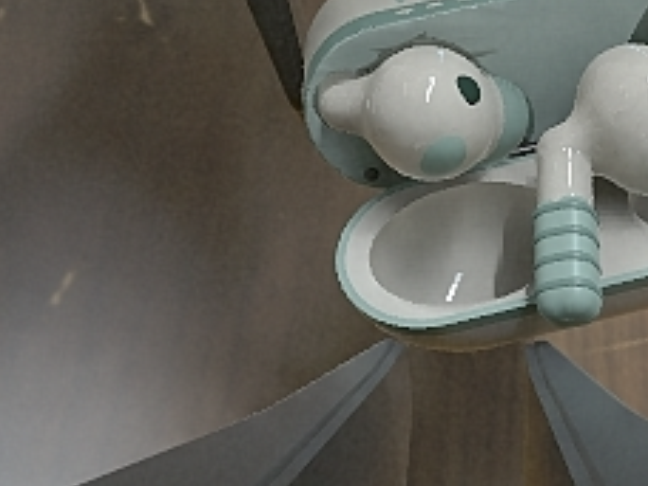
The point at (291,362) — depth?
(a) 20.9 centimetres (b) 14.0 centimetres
(a)
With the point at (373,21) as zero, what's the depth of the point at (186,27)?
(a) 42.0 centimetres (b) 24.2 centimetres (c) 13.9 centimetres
(c)
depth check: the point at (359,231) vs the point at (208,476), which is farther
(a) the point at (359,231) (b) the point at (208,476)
(a)
